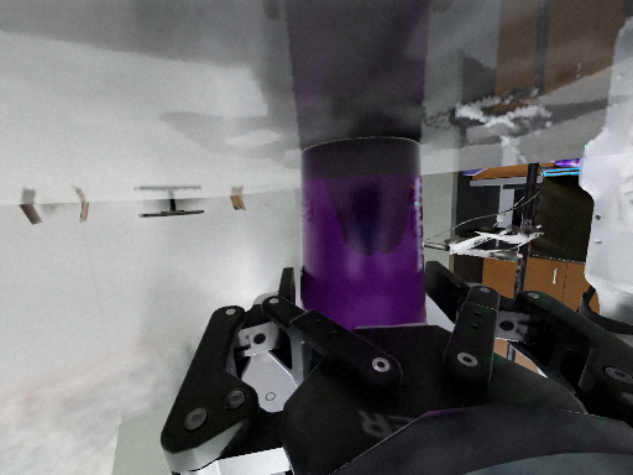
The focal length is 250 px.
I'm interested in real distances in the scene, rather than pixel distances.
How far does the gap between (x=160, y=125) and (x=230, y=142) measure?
3.3 cm

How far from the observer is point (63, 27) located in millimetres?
36

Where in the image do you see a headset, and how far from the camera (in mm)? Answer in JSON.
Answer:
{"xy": [456, 244], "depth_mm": 911}

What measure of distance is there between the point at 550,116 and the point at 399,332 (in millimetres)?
100

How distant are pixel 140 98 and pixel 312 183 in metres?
0.08

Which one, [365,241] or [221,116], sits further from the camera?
[365,241]

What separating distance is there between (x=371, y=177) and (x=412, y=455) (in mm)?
96

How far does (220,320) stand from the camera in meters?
0.10

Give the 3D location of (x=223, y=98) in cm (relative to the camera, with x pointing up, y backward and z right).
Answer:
(3.6, -6.3, -2.4)

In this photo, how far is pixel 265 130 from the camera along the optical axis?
95mm

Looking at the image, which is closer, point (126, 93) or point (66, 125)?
point (126, 93)

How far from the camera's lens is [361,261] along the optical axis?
11.7cm

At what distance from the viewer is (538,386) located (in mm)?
70

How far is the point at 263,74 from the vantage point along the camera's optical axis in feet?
0.17

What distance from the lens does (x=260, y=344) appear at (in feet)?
0.36

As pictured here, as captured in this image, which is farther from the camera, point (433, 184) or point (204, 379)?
point (433, 184)

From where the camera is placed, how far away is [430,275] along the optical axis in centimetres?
15.4

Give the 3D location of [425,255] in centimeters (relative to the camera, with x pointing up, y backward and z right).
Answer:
(-14.1, -193.9, 85.8)
